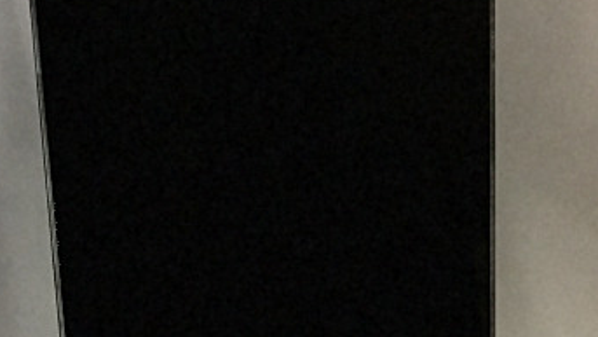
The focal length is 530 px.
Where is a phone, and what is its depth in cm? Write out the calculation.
Location: (196, 290)
Endpoints: (50, 240), (494, 240)
Span in pixels = 494 − 50 = 444 px
True span ≈ 7.1 cm
Depth = focal length × true span ÷ span in pixels = 530 × 7.1 ÷ 444 = 8.5 cm
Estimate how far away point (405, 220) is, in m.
0.084
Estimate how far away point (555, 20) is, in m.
0.159
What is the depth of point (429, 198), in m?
0.084
